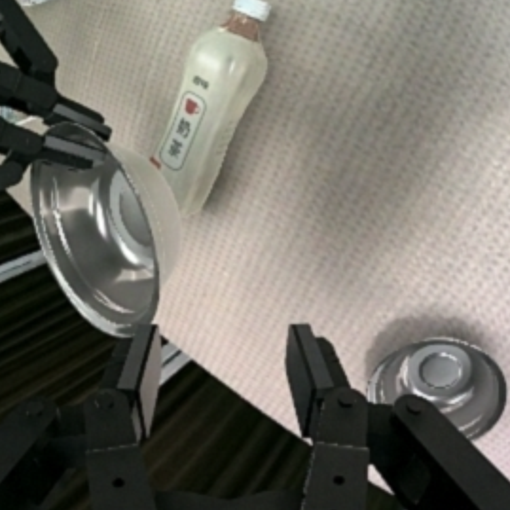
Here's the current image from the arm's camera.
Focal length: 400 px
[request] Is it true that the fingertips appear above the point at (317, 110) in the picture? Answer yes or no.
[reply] No.
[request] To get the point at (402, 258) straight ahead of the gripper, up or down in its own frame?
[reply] Down.
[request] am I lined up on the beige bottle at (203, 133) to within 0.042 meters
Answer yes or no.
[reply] No.
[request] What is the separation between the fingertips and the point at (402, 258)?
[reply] About 0.244 meters.
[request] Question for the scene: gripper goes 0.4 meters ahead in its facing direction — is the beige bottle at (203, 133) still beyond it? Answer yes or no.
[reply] No.
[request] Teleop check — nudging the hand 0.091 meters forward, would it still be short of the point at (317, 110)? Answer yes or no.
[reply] Yes.
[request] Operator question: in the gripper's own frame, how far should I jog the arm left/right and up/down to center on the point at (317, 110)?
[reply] Right: 0.084 meters, then up: 0.074 meters.
